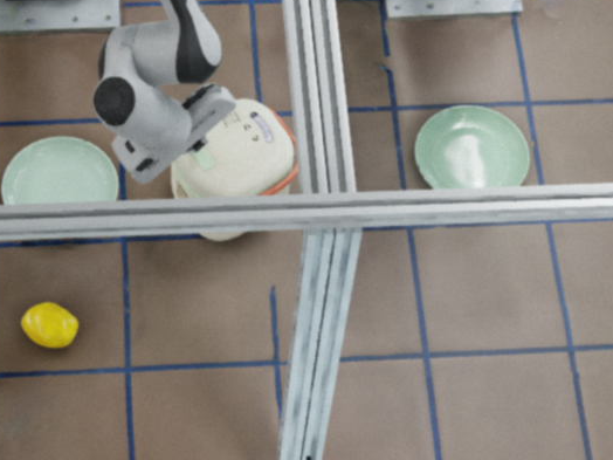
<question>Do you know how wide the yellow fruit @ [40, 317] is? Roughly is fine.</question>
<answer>0.1 m</answer>
